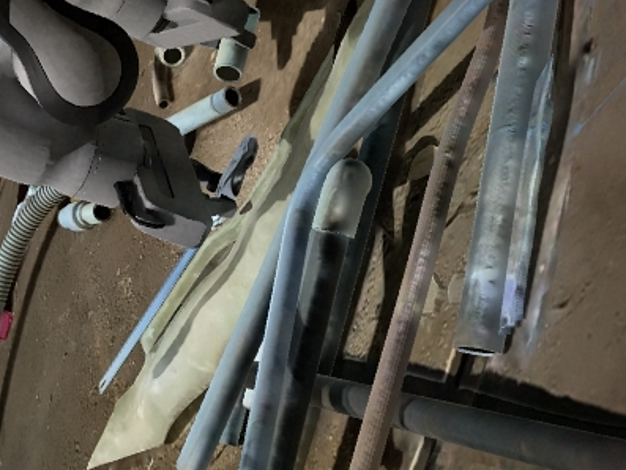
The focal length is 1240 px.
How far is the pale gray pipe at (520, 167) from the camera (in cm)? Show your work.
Physical span ≈ 4.4 cm
Edge pixels: (484, 161), (542, 171)
Span in the image = √((542 - 484)² + (171 - 161)²) = 59 px
Depth = focal length · physical span / span in the image = 1240 · 4.4 / 59 = 92.5 cm
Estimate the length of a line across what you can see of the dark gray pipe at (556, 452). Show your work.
Physical span ≈ 2.8 cm
Edge pixels: (552, 469), (563, 426)
Span in the image = √((563 - 552)² + (469 - 426)²) = 44 px
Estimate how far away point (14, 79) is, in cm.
117.7
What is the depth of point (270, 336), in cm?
105.0
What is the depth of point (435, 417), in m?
0.897
